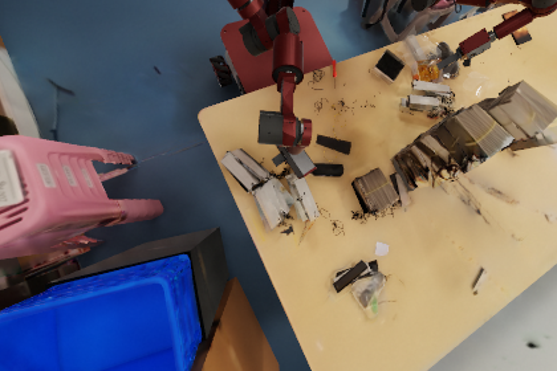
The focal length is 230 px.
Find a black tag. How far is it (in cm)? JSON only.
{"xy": [350, 278], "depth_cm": 73.8}
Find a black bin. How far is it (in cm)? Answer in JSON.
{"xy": [206, 281], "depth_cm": 87.7}
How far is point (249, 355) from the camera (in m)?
1.014
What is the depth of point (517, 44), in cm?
107.4
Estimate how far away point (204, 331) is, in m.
0.745
